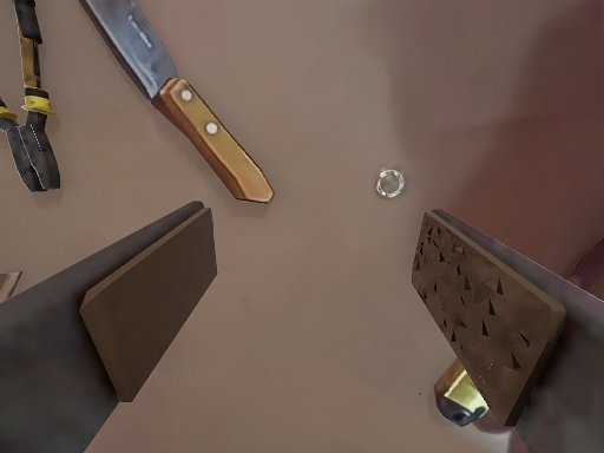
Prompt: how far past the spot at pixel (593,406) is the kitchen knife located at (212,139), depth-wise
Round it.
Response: Approx. 0.17 metres.

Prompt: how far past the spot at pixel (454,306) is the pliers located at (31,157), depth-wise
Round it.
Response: Approx. 0.15 metres.

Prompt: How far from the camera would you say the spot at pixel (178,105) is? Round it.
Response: Approx. 0.20 metres.

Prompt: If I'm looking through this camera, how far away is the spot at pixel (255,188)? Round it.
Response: Approx. 0.21 metres.

